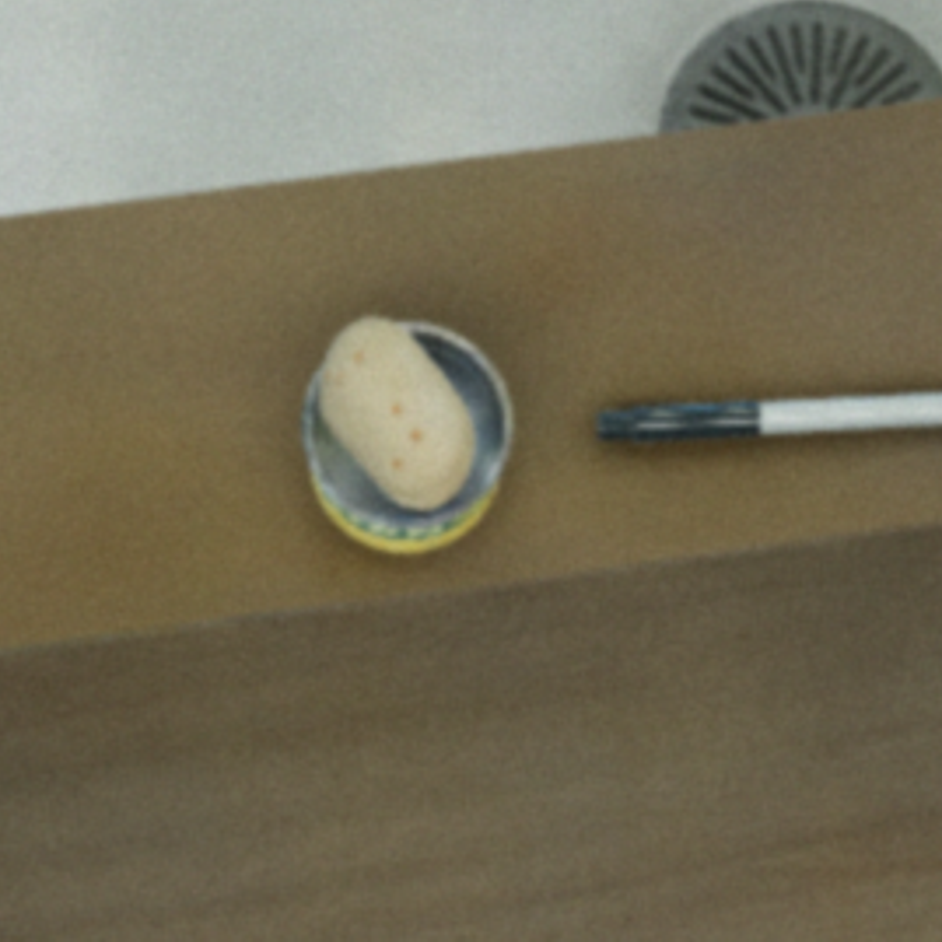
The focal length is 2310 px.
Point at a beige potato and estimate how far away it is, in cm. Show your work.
Location: (376, 421)
Edge pixels: (333, 342), (461, 485)
Size in pixels = sqrt((461 - 333)^2 + (485 - 342)^2) = 192 px
True size: about 5.8 cm
Distance = focal length * true size / size in pixels = 2310 * 5.8 / 192 = 69.8 cm
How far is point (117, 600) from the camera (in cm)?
76.2
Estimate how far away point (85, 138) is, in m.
1.666
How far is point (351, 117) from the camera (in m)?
1.678
